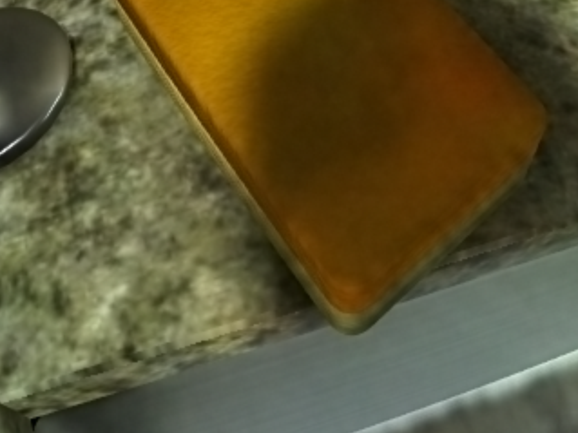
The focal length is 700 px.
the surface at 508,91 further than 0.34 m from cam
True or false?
False.
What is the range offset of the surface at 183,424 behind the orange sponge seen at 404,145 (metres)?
0.064 m.
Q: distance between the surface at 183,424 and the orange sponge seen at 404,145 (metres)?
0.113 m.
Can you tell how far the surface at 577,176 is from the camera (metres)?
0.159 m.
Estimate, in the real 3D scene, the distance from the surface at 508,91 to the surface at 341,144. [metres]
0.037 m.
